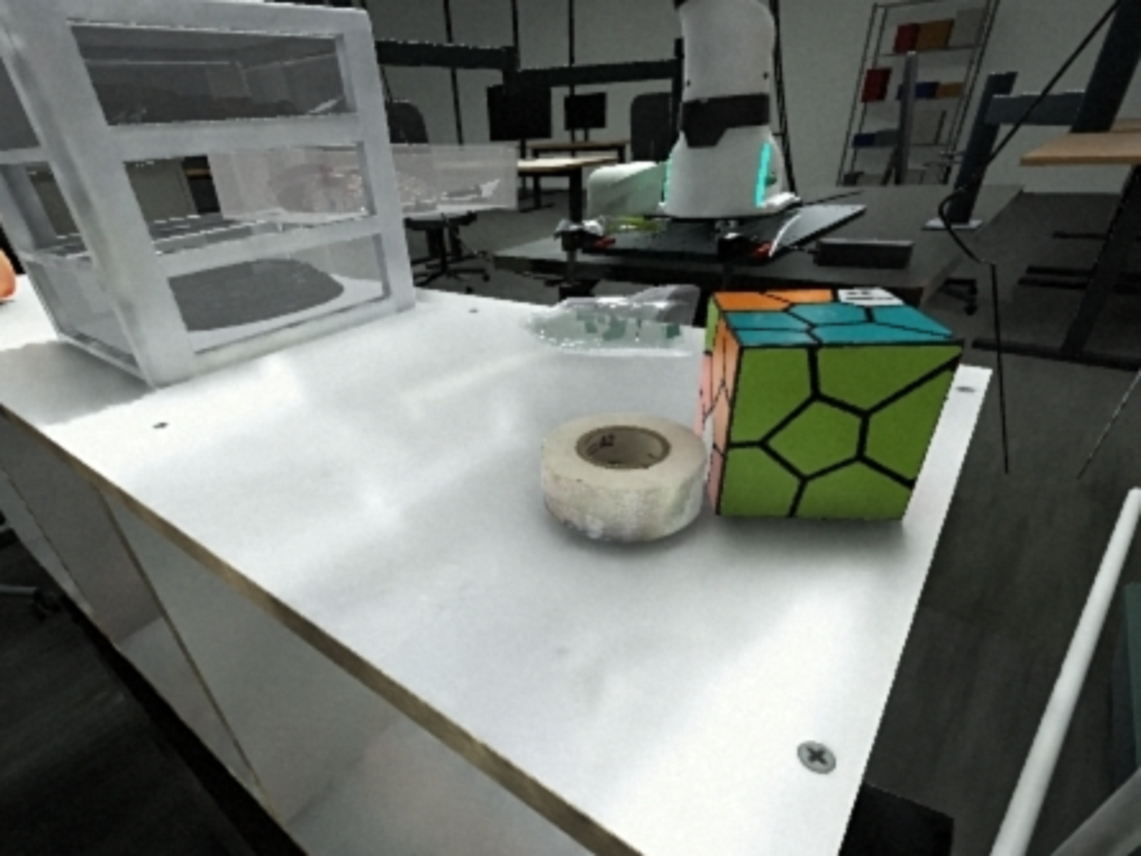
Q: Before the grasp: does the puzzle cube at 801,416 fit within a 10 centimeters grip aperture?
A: Yep.
